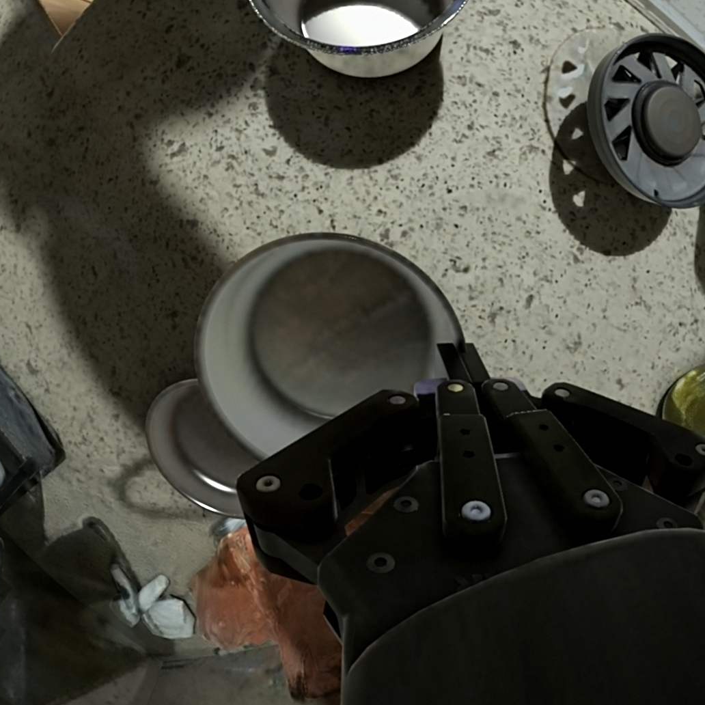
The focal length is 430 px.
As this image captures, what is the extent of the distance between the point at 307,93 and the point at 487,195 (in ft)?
0.416

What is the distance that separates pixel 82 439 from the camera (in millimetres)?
363

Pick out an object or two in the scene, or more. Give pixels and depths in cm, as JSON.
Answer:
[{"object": "black dish rack", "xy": [6, 492], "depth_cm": 33.7}]

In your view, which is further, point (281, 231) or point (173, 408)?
point (173, 408)

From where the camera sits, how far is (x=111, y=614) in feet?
1.715

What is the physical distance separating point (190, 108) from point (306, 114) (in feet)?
0.258

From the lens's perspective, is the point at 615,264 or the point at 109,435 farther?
the point at 109,435

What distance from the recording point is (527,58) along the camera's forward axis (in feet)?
0.665

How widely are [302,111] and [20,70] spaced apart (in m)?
0.256

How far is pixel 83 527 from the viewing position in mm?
426

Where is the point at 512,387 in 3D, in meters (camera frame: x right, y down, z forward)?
(0.048, 0.011, 0.125)

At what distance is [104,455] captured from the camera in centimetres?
36.7

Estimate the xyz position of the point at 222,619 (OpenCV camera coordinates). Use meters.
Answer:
(-0.129, 0.257, 0.350)

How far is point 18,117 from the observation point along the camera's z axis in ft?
0.791

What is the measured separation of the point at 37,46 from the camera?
216 millimetres

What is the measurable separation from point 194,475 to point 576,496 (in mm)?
341

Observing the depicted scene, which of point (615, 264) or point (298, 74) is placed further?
point (615, 264)

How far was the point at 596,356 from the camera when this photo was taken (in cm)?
27.6
